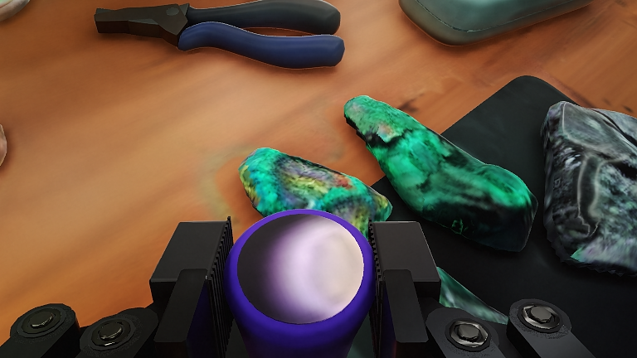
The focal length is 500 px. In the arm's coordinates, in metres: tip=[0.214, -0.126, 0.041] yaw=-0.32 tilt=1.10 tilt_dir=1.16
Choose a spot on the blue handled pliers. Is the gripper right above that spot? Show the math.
Blue handled pliers: pixel (322, 50)
Spot straight below the gripper: (277, 331)
Offset right in the picture ≈ 0.020 m
Offset up in the picture ≈ 0.162 m
Picture right, in the arm's axes = (cos(yaw), sin(yaw)) = (cos(-0.32), sin(-0.32)) = (0.949, -0.315)
Picture up, in the arm's axes = (-sin(yaw), cos(yaw)) = (0.315, 0.949)
Move = offset right × picture right + offset up × picture up = 0.020 × (0.949, -0.315) + 0.162 × (0.315, 0.949) = (0.070, 0.147) m
Target = tip + move = (0.214, -0.126) + (0.070, 0.147) = (0.284, 0.021) m
Distance to move = √(0.070² + 0.147²) = 0.163 m
Lined up (within 0.02 m)? 0.163 ≥ 0.02, so no
